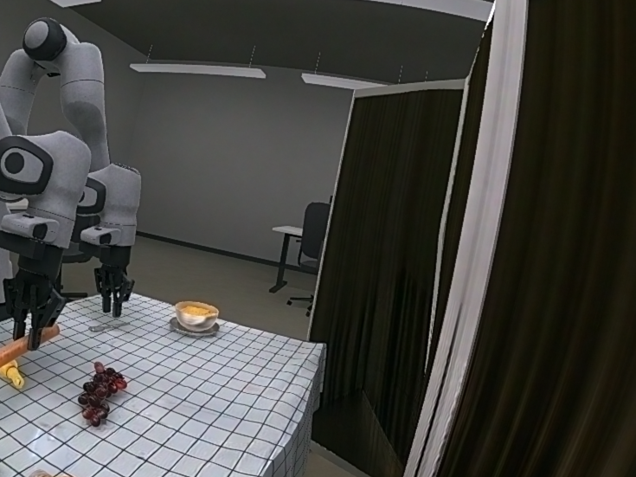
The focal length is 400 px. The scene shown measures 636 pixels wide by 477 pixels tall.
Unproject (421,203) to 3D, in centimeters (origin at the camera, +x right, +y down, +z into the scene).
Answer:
(27.2, -9.2, 103.2)

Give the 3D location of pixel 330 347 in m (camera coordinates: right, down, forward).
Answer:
(0.038, 0.362, 1.307)

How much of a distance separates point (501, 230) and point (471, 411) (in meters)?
0.256

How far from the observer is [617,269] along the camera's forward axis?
1.167 feet

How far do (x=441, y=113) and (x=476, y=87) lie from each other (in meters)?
0.353

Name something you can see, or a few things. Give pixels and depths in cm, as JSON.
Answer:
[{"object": "wooden rolling pin", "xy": [16, 351], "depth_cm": 48.8}]

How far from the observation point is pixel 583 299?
387mm

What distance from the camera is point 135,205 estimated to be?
0.845 m

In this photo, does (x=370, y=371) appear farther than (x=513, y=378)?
Yes

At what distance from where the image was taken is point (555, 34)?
43.3 cm

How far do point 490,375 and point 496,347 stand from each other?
0.040 m

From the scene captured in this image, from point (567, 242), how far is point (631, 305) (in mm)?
109

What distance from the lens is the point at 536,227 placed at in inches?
17.75

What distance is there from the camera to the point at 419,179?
1.042 metres

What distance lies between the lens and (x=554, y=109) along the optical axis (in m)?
0.437

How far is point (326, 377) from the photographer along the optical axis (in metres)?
1.329

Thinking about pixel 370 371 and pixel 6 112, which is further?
pixel 370 371

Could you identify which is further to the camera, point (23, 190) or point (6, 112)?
point (6, 112)
